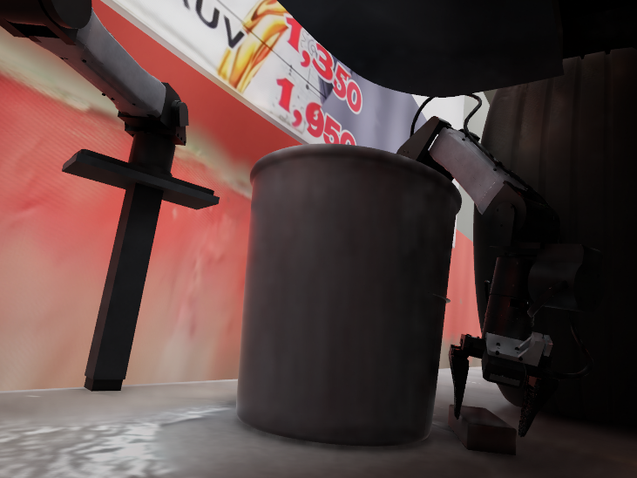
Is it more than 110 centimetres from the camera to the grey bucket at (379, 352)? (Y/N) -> N
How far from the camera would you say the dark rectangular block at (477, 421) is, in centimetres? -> 49.6
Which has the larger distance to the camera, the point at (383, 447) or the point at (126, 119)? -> point at (126, 119)
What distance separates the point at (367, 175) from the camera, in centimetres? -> 46.7
